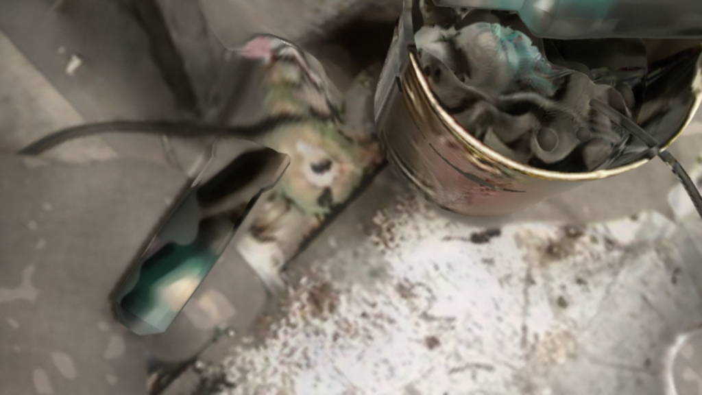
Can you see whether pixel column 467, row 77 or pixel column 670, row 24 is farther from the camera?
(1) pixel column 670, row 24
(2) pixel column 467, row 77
(2)
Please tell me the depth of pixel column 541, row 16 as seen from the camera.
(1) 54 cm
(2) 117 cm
(1)
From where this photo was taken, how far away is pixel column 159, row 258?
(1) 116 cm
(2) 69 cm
(2)
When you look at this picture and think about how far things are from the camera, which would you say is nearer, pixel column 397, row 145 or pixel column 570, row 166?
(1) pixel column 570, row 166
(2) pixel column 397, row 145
(1)
